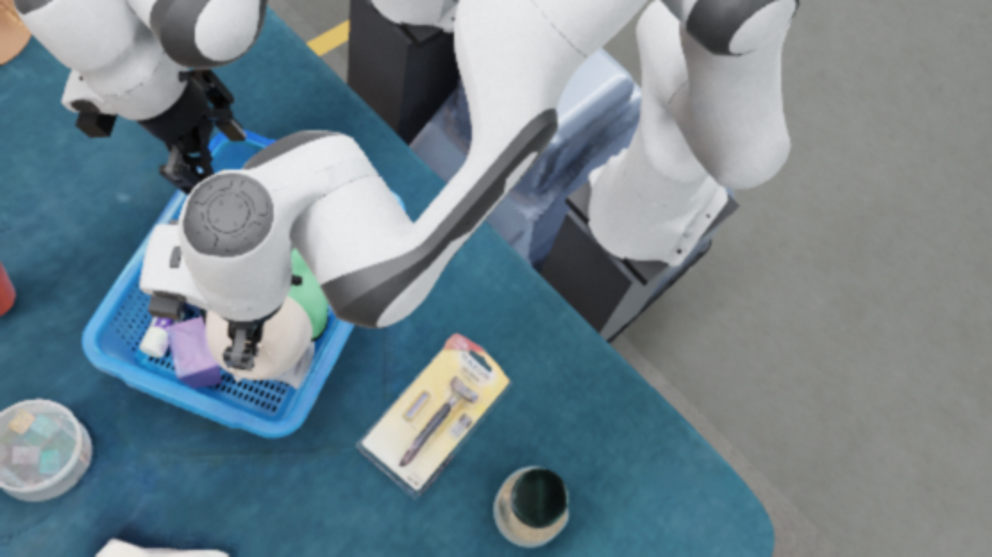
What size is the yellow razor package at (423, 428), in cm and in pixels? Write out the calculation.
Actual size ≈ 20.4 cm
Endpoints: (384, 474), (489, 355)
Size in the image = √((489 − 384)² + (474 − 355)²) = 159 px
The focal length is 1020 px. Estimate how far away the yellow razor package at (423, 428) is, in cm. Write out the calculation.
Depth = focal length × actual size / size in the image = 1020 × 20.4 / 159 = 130.9 cm
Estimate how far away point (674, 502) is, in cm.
131.3
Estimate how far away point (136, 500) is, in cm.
117.9
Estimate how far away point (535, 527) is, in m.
1.184
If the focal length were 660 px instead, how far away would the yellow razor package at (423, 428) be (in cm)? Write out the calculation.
Depth = focal length × actual size / size in the image = 660 × 20.4 / 159 = 84.7 cm
